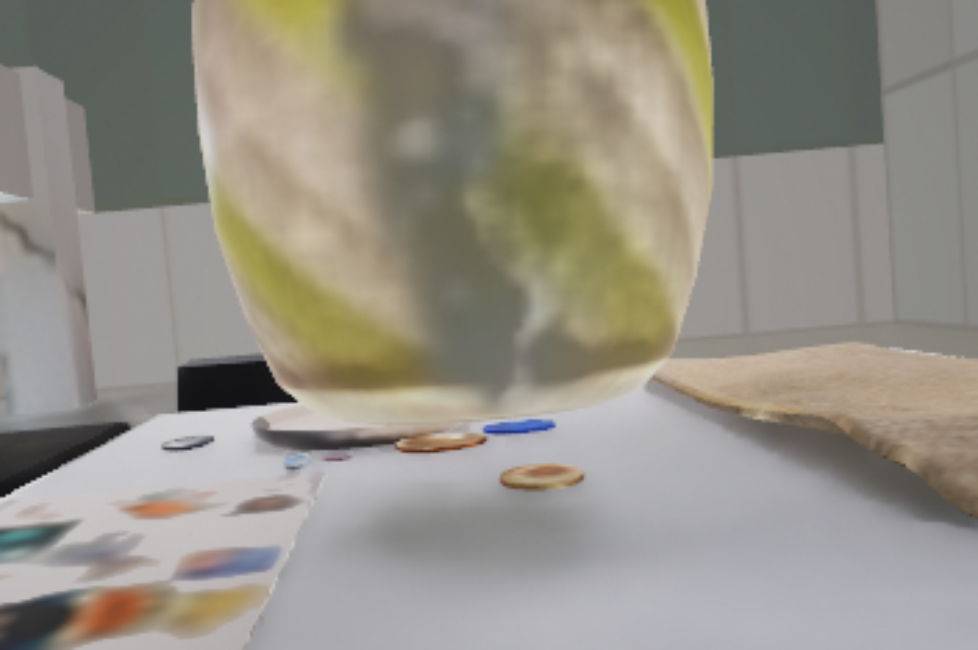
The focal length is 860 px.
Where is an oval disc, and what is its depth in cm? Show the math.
Location: (562, 476)
Edges: (500, 477), (582, 477)
Span in the image = 582 - 500 = 82 px
Physical span ≈ 3.6 cm
Distance = focal length * physical span / span in the image = 860 * 3.6 / 82 = 37.8 cm
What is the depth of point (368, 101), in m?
0.23
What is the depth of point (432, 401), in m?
0.26
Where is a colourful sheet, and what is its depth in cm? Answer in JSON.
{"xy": [106, 581], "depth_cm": 28.6}
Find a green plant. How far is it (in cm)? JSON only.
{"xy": [420, 118], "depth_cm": 22.9}
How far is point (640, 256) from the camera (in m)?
0.25
